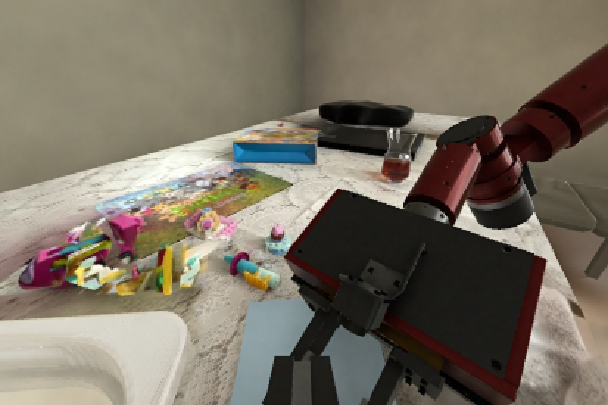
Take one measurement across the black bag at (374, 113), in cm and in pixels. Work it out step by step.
Actual size ~ 39.6 cm
Endpoints: (319, 110), (413, 116)
Apparent size = sqrt((413 - 319)**2 + (116 - 110)**2) = 94 px
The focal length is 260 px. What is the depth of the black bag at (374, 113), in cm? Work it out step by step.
Distance from the camera = focal length * actual size / apparent size = 260 * 39.6 / 94 = 109.5 cm
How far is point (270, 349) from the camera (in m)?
0.226
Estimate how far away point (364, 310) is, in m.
0.133
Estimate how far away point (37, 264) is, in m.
0.257
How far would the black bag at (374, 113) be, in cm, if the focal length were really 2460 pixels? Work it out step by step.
Distance from the camera = focal length * actual size / apparent size = 2460 * 39.6 / 94 = 1036.3 cm
